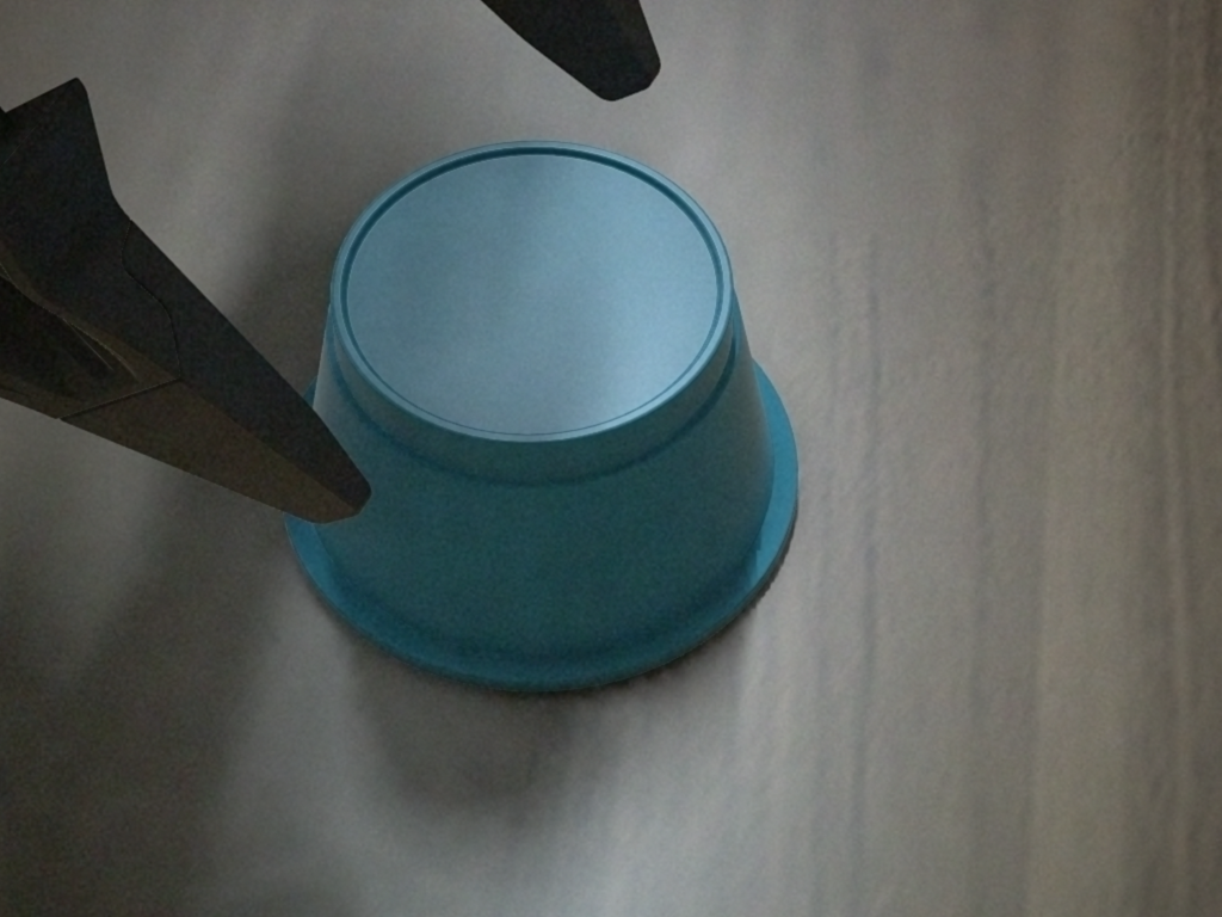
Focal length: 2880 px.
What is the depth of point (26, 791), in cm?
39.0
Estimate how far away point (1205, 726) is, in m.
0.395
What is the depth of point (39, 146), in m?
0.313
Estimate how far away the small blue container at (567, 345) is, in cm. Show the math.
Actual span ≈ 7.7 cm
Edges: (508, 690), (602, 149)
Span in pixels = √((602 − 508)² + (690 − 149)²) = 549 px
Distance from the camera = focal length × actual span / span in pixels = 2880 × 7.7 / 549 = 40.4 cm
